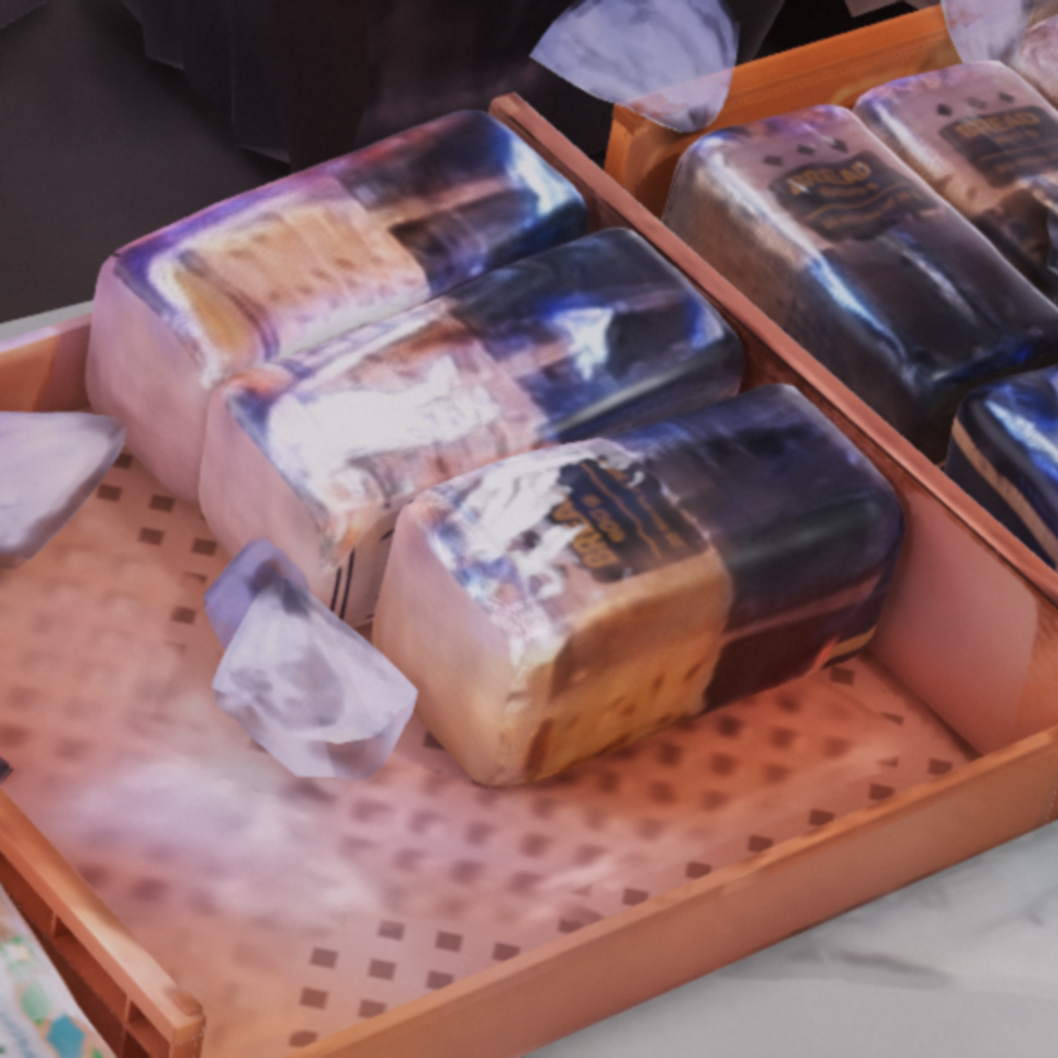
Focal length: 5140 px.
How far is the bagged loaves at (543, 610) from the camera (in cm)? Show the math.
Actual size ≈ 33.9 cm
Edges: (242, 729), (884, 477)
Size in the image = sqrt((884 - 242)^2 + (729 - 477)^2) = 690 px
Distance = focal length * actual size / size in the image = 5140 * 33.9 / 690 = 252.5 cm
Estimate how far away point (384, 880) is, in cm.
238.6
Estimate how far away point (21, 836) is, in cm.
221.0
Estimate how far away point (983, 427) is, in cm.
254.1
